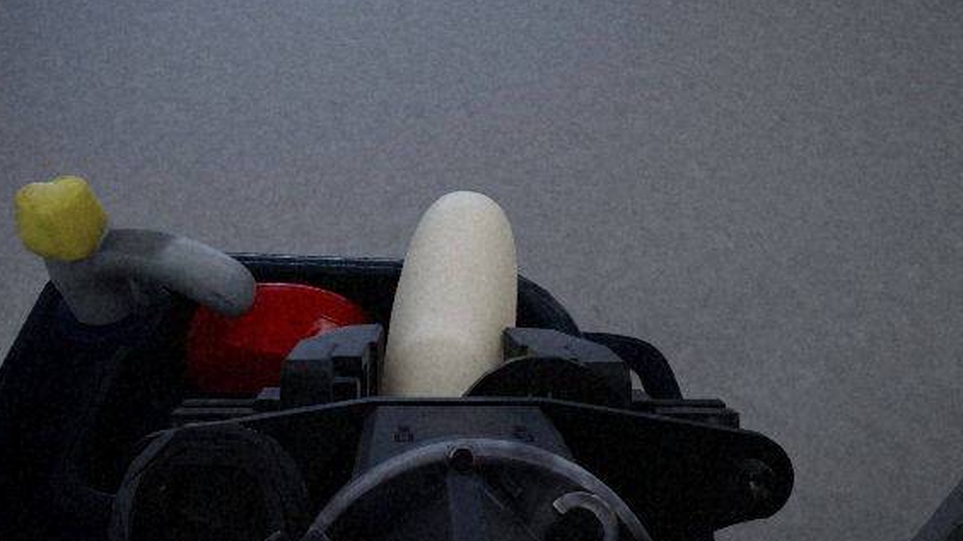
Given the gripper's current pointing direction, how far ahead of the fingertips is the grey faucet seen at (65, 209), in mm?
38 millimetres.
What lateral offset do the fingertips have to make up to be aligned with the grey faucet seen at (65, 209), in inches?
4 inches to the left to line up with the grey faucet seen at (65, 209).
